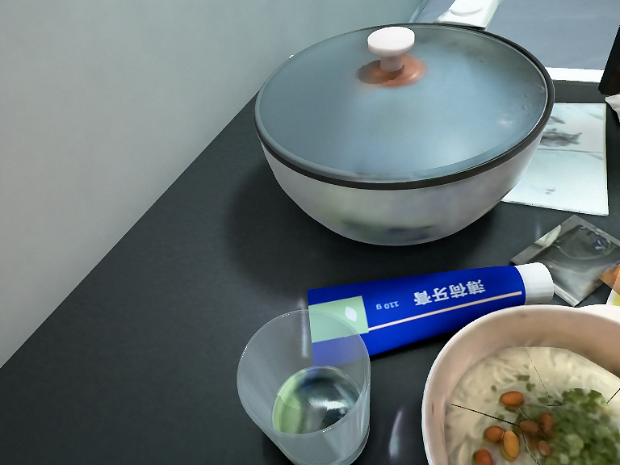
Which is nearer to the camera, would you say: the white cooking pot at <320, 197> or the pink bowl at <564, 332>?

The pink bowl

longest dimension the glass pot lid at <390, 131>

23.2 centimetres

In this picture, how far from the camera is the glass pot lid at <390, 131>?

31.0 centimetres

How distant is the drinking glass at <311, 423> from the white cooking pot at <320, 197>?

16.2 centimetres

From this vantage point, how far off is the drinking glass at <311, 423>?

29.7 centimetres

